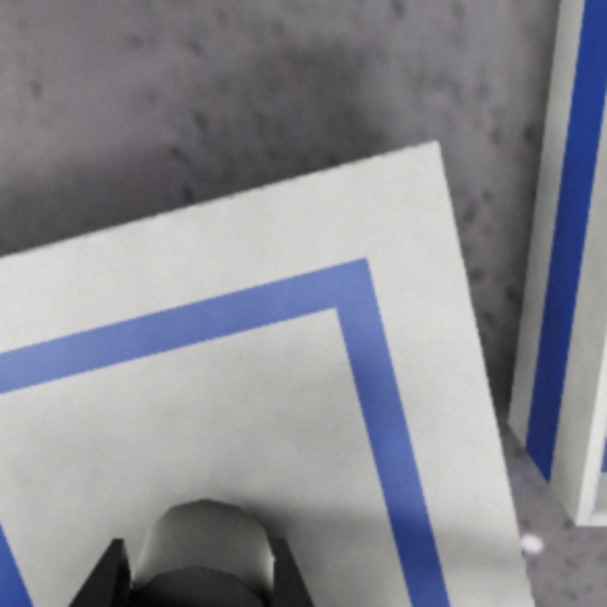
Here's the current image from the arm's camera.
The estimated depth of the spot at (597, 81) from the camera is 134 millimeters.
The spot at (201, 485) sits 126 millimeters from the camera.
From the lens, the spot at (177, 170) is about 156 millimeters away.
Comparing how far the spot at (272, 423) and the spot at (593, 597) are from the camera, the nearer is the spot at (272, 423).
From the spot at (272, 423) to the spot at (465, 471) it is 30 millimeters.
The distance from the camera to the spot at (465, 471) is 127 millimeters.
